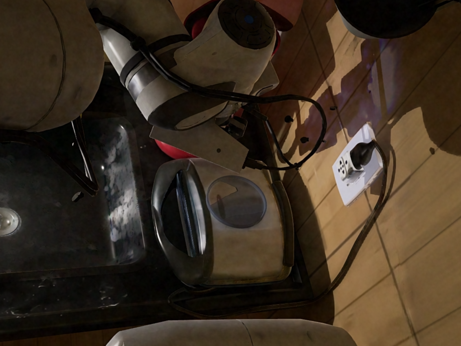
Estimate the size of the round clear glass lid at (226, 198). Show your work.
True span ≈ 10.3 cm
Opposite edges: (206, 192), (265, 211)
Span in the image = sqrt((265 - 206)^2 + (211 - 192)^2) = 62 px
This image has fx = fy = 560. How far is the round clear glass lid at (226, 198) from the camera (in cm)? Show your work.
Depth = focal length * true span / span in the image = 560 * 10.3 / 62 = 93.0 cm
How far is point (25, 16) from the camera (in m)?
0.367
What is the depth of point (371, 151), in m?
0.781
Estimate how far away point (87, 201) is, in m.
1.062
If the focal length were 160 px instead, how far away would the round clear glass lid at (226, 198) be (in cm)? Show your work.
Depth = focal length * true span / span in the image = 160 * 10.3 / 62 = 26.6 cm
